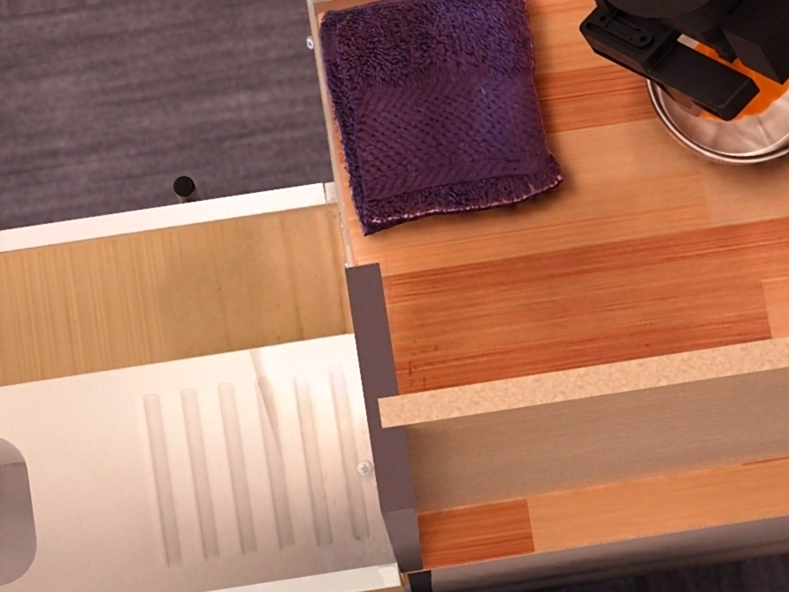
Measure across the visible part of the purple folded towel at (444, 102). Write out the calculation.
Real span ≈ 10.3 cm
Endpoints: (336, 125), (534, 84)
Apparent span = √((534 − 336)² + (125 − 84)²) = 202 px
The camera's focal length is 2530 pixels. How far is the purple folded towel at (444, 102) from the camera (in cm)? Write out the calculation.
Depth = focal length × real span ÷ apparent span = 2530 × 10.3 ÷ 202 = 129.0 cm
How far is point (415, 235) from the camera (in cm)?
128.0
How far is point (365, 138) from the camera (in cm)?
127.7
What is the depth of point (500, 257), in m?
1.28
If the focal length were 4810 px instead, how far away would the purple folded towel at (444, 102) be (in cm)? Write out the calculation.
Depth = focal length × real span ÷ apparent span = 4810 × 10.3 ÷ 202 = 245.3 cm
